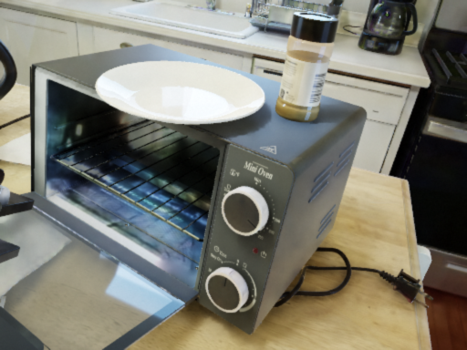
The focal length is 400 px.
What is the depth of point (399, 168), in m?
1.700
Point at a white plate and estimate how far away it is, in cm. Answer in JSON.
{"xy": [204, 91], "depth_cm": 46.1}
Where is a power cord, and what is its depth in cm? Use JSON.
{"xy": [401, 286], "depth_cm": 50.8}
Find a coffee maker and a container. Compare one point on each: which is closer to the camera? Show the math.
Coffee maker: pixel (383, 14), depth: about 169.2 cm
Container: pixel (306, 85), depth: about 40.1 cm
Depths: 40.1 < 169.2
Answer: container
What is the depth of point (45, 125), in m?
0.508
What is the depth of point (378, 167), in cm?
169.8
